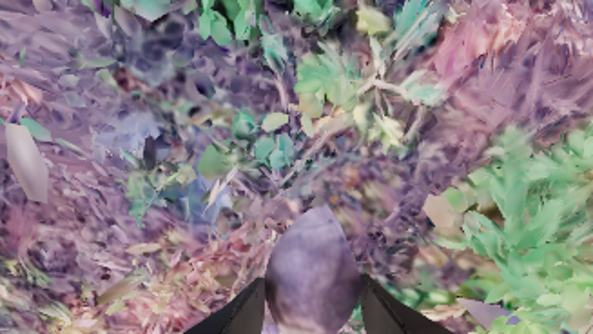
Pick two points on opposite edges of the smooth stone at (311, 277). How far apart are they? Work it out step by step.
Physical size ≈ 4.5 cm
Edge pixels: (266, 297), (355, 259)
Apparent size = √((355 - 266)² + (297 - 259)²) = 97 px
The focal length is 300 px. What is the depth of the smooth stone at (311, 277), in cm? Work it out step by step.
Distance from the camera = focal length × physical size / apparent size = 300 × 4.5 / 97 = 13.9 cm
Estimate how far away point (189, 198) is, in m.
0.219
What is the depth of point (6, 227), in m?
0.246
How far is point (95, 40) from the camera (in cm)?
19.5
